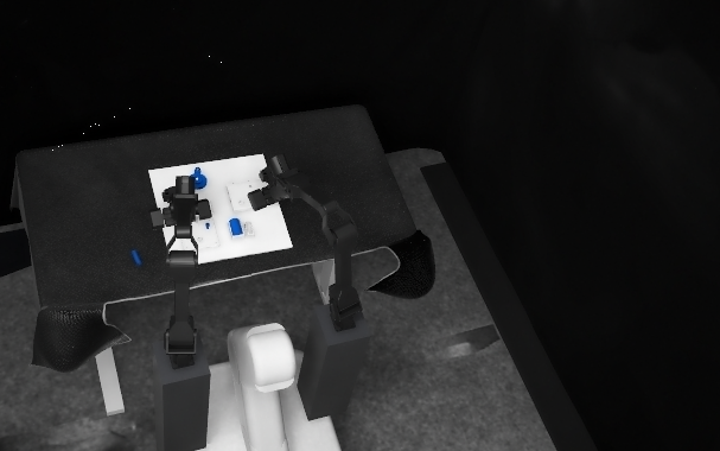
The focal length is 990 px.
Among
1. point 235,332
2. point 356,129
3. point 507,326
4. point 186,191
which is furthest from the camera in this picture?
point 507,326

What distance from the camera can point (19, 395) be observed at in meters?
3.610

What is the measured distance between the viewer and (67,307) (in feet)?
9.679

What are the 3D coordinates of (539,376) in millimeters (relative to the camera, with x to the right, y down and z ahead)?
(715, 604, 3947)

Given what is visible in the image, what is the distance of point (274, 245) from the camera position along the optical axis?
3.183 meters

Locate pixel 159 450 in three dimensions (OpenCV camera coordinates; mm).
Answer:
(-692, 776, 3454)

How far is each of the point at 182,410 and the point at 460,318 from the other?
1412mm

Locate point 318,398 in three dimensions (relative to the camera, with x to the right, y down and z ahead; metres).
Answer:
(-0.139, 0.576, 3.326)

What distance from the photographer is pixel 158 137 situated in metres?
3.366

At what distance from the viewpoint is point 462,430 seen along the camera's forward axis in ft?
12.425

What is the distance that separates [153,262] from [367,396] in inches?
44.04

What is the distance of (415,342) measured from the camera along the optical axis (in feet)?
13.046

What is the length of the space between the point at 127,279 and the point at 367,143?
96.9 centimetres

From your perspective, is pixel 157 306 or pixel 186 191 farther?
pixel 157 306

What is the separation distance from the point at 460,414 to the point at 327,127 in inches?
48.32

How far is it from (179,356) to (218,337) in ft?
3.307

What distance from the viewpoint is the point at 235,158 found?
335.7 centimetres

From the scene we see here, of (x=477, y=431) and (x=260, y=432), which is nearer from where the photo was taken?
(x=260, y=432)

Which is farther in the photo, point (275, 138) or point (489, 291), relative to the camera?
point (489, 291)

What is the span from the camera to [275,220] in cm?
323.9

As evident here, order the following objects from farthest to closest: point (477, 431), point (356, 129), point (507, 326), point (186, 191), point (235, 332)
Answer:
point (507, 326)
point (477, 431)
point (356, 129)
point (235, 332)
point (186, 191)

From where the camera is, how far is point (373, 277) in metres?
4.123

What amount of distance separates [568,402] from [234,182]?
1.614 m
